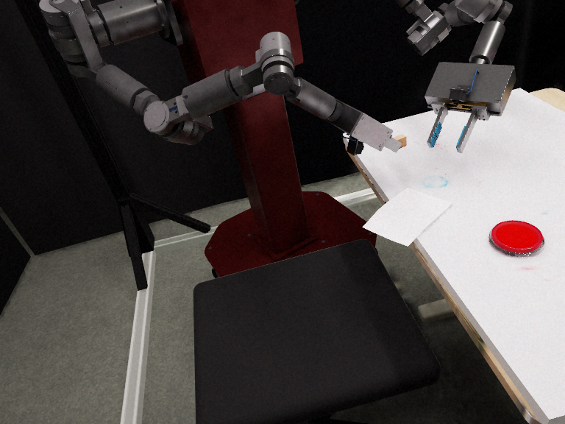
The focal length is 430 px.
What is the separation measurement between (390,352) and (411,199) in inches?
11.78

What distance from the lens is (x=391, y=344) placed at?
0.816 meters

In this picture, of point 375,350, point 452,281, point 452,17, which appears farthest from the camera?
point 452,17

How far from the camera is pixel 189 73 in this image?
1.117m

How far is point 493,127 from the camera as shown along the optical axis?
1.026m

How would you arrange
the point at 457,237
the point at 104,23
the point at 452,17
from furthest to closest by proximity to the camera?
1. the point at 452,17
2. the point at 104,23
3. the point at 457,237

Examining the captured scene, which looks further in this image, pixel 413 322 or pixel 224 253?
pixel 224 253

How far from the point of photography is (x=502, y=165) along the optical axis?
89.8cm

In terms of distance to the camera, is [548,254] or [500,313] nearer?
[500,313]

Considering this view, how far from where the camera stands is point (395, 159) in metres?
0.995

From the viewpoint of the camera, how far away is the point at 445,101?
0.859m

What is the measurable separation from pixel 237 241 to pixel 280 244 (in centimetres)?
19.7

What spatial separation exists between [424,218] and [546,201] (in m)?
0.220

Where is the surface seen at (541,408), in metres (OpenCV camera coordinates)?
(0.303, 0.229, 0.503)

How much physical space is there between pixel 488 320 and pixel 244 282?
56.2cm

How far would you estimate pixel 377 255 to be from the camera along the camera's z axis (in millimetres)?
1021

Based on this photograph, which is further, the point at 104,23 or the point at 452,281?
the point at 104,23

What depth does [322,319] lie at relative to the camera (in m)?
0.892

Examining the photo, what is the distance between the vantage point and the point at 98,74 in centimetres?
90.2

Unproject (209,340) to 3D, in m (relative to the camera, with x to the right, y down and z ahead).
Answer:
(-0.154, 0.270, 0.905)

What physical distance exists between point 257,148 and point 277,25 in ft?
1.028

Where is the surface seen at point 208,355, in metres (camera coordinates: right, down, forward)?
(-0.150, 0.291, 0.875)

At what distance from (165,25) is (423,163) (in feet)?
2.110
